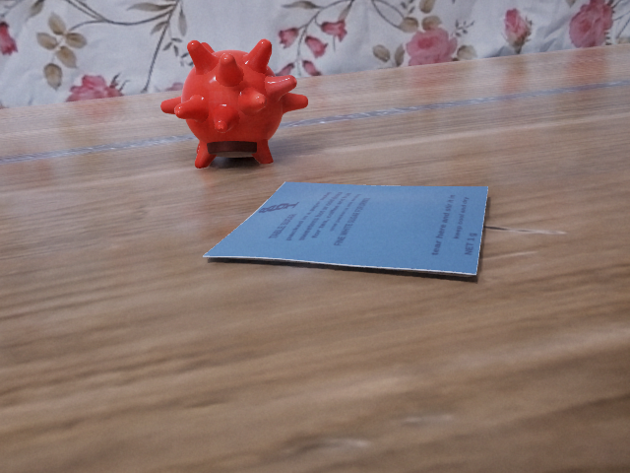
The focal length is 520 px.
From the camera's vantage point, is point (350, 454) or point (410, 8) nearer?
point (350, 454)

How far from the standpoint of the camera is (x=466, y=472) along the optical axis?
0.079 meters

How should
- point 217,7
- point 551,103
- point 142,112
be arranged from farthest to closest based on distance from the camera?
point 217,7 → point 142,112 → point 551,103

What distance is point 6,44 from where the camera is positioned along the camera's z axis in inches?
20.70

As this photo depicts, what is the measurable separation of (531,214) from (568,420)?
0.095 metres

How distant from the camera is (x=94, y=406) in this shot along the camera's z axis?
9.9 centimetres

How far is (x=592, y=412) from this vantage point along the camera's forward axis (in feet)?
0.288

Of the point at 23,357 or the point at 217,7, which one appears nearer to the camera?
the point at 23,357

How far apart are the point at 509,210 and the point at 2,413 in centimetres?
15.1

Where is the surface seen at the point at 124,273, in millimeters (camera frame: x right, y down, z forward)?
(-55, 11, 152)

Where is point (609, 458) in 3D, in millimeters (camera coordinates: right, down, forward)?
(44, 33, 79)

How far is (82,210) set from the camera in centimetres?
20.9

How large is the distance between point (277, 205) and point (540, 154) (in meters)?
0.125

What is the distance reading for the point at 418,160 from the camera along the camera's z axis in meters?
0.238

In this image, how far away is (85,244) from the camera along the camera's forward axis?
175 millimetres

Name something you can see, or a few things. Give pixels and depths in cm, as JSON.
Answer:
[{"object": "light blue rectangle", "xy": [381, 236], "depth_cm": 15.2}, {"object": "red spiky ball", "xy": [247, 100], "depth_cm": 22.9}]

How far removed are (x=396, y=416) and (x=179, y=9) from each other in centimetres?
55.1

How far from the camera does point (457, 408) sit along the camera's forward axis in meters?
0.091
